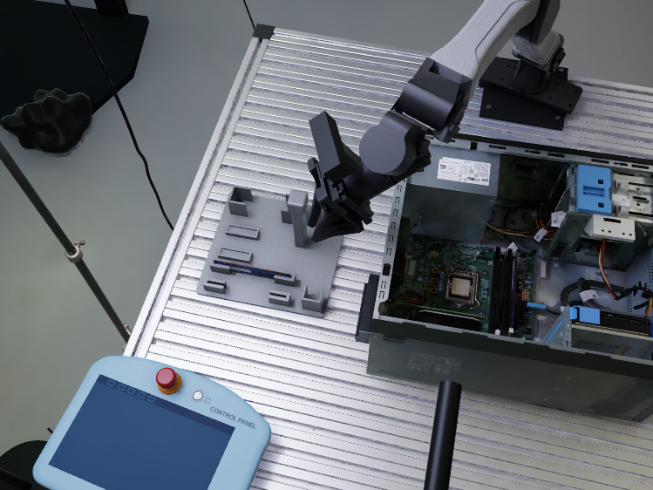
Based on this photo, what's the distance between the grey fixture tray at (262, 242) and the processor at (460, 287)? 34.7 centimeters
How far is the ram stick at (245, 270) from point (586, 143)? 69.4 centimeters
Which is nearer to the camera, would you say: the disk at (576, 319) or the processor at (460, 287)? the disk
Depth reading at the ram stick at (245, 270)? 111.1 centimeters
In this photo, does point (493, 236) lie less than 60 centimeters from the point the shot was taken from? no
At what distance from the camera does the grey fixture tray at (262, 242) appear? 115.6 centimeters
Point (208, 103) and point (530, 472): which of them is farther from the lens? point (208, 103)
